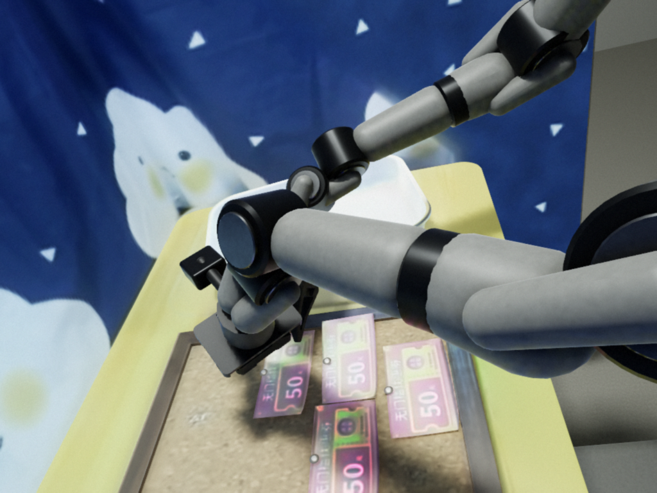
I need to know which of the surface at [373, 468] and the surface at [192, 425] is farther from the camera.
The surface at [192, 425].
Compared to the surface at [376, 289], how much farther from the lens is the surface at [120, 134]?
Roughly 60 centimeters.
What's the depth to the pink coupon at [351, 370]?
Roughly 60 centimeters.
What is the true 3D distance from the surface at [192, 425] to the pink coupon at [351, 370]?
Roughly 20 centimeters.
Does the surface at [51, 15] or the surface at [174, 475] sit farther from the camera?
The surface at [51, 15].
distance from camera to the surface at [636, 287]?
Roughly 19 centimeters.
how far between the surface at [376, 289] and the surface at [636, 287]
Roughly 15 centimeters.
